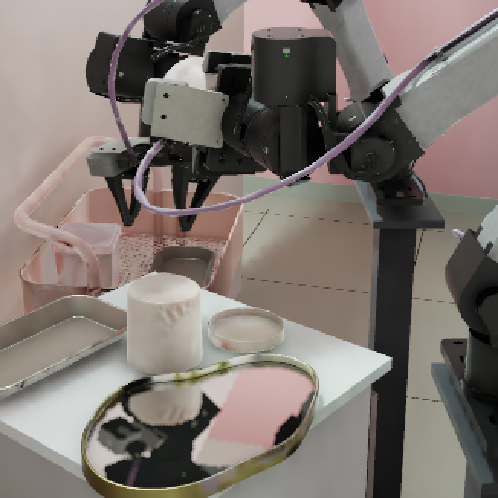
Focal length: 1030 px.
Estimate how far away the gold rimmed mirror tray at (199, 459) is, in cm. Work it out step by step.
True size ~ 23.3 cm
Opposite edges: (81, 458), (317, 407)
Apparent size = sqrt((317 - 81)**2 + (458 - 407)**2) = 241 px
Distance = focal length * true size / apparent size = 1030 * 23.3 / 241 = 99.6 cm
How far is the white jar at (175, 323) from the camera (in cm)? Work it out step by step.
True size ~ 8.0 cm
Opposite edges: (127, 323), (201, 323)
Apparent size = 201 - 127 = 74 px
Distance = focal length * true size / apparent size = 1030 * 8.0 / 74 = 111.4 cm
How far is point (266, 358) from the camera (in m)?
1.11
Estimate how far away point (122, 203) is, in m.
1.26
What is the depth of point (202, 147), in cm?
98.8
